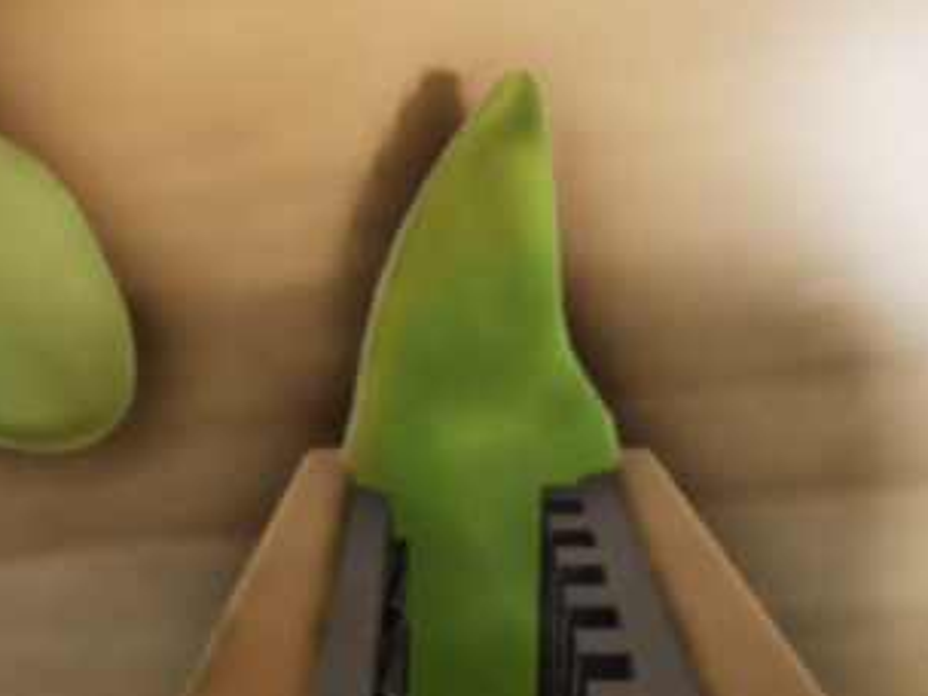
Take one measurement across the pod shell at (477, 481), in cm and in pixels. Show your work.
Physical span ≈ 1.3 cm
Edge pixels: (390, 495), (619, 459)
Apparent span = √((619 − 390)² + (495 − 459)²) = 232 px
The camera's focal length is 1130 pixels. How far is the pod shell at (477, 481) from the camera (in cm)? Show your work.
Distance from the camera = focal length × physical span / apparent span = 1130 × 1.3 / 232 = 6.3 cm
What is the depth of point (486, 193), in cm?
5.8
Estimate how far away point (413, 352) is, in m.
0.061
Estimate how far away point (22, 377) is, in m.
0.064
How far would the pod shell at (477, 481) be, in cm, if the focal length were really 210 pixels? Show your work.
Distance from the camera = focal length × physical span / apparent span = 210 × 1.3 / 232 = 1.2 cm
